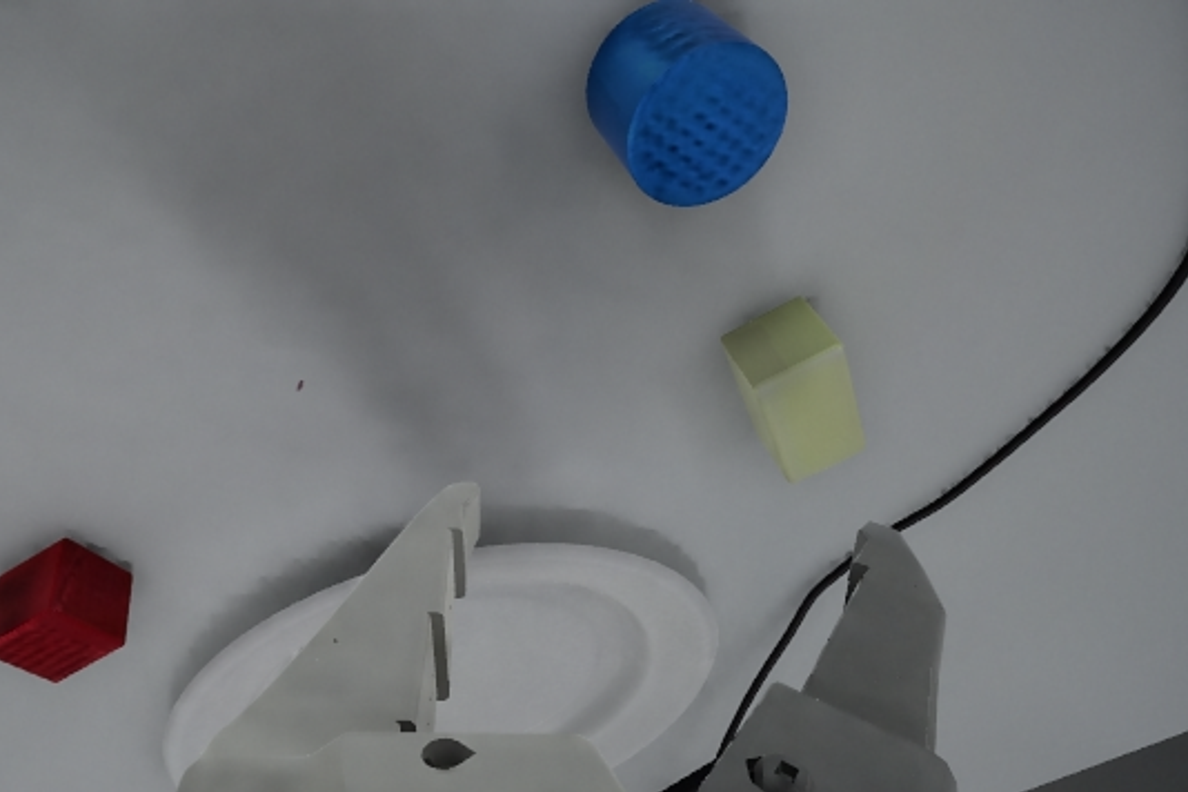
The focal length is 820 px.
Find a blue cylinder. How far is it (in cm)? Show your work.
Pixel: (695, 107)
Edges: (600, 43), (762, 165)
Span in the image = √((762 - 600)² + (165 - 43)²) = 203 px
Physical span ≈ 3.3 cm
Depth = focal length × physical span / span in the image = 820 × 3.3 / 203 = 13.3 cm
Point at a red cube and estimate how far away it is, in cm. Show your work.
Pixel: (45, 624)
Edges: (35, 674), (86, 549)
Span in the image = √((86 - 35)² + (674 - 549)²) = 135 px
Physical span ≈ 2.8 cm
Depth = focal length × physical span / span in the image = 820 × 2.8 / 135 = 17.0 cm
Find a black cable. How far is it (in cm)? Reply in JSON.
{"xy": [1153, 312], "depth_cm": 21.4}
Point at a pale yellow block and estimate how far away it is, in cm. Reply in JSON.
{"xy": [779, 383], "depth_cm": 17.4}
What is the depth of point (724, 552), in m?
0.25
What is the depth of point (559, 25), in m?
0.13
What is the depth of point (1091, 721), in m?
0.45
